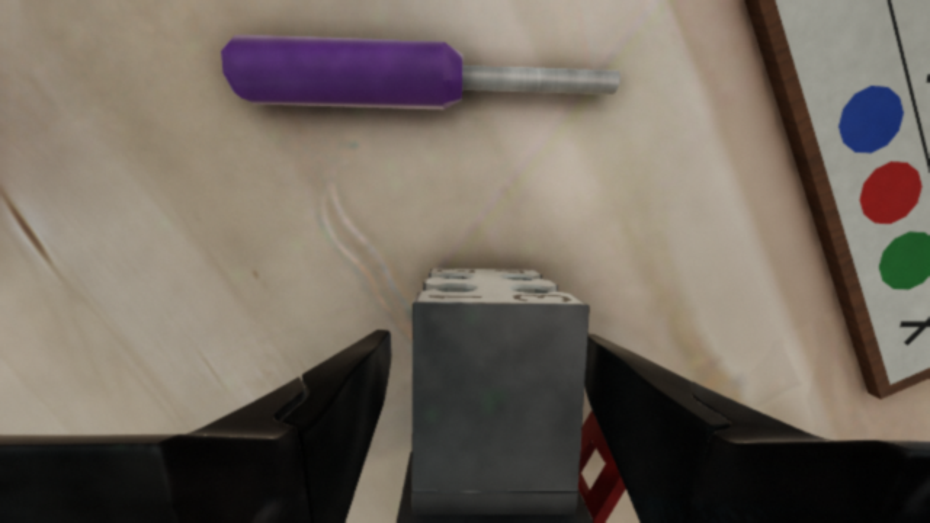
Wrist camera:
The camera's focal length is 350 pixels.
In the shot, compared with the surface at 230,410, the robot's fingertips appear higher.
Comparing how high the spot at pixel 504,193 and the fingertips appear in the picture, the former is higher.
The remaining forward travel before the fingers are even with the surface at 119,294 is 3 centimeters.
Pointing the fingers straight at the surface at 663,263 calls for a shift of 7 centimeters to the right and 2 centimeters up.
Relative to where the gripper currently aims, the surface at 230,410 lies 10 centimeters to the left and 4 centimeters down.
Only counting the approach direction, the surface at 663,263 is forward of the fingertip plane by 3 centimeters.
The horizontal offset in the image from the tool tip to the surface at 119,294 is 14 centimeters to the left.
